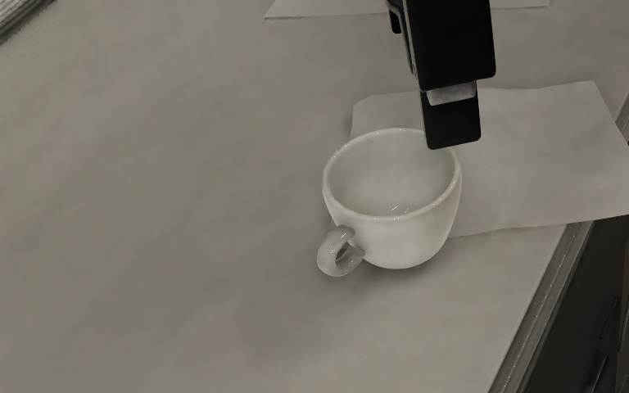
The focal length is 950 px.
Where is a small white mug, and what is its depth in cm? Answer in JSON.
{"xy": [401, 222], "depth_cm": 41.2}
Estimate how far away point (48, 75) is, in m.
0.64
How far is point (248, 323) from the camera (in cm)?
44.5
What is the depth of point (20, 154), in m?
0.58
